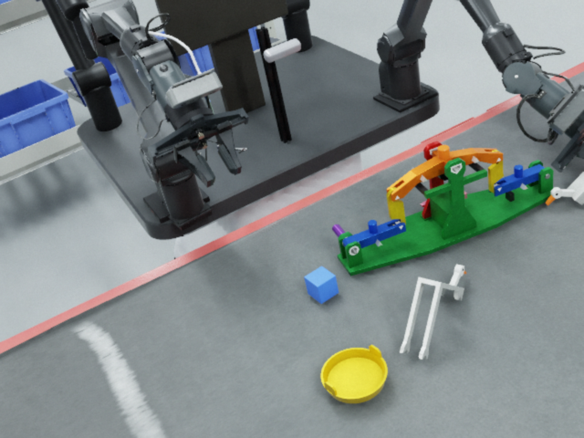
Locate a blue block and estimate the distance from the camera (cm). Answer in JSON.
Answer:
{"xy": [318, 281], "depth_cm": 104.1}

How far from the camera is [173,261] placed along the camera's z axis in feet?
4.003

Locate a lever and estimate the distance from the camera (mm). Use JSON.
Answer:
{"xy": [385, 228], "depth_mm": 1095}

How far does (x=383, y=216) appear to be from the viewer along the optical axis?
1210 mm

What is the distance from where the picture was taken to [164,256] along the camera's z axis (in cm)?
260.6

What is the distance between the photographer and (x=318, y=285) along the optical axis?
1.035 meters

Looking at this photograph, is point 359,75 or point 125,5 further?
point 359,75

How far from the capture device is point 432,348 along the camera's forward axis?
0.942m

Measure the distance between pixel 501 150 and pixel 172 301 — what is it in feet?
2.219

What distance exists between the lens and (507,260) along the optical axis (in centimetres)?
105.8

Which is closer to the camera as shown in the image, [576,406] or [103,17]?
[576,406]

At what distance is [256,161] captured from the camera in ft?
5.010

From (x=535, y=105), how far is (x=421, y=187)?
287 mm

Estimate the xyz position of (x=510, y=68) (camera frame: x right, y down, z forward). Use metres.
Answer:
(0.376, -0.258, 1.189)

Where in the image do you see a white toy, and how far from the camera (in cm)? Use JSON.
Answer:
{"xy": [573, 190], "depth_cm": 112.9}

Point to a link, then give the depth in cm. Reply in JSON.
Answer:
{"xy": [395, 205], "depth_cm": 108.0}

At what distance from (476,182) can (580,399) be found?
1.637 feet

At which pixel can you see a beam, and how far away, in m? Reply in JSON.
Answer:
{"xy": [415, 174], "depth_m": 1.060}

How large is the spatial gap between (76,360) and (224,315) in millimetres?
235

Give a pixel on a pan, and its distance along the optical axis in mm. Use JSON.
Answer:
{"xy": [369, 369], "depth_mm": 916}

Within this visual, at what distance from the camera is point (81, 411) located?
97.1 centimetres

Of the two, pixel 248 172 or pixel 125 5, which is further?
pixel 248 172

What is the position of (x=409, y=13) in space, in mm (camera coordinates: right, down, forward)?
(243, -427, 1433)
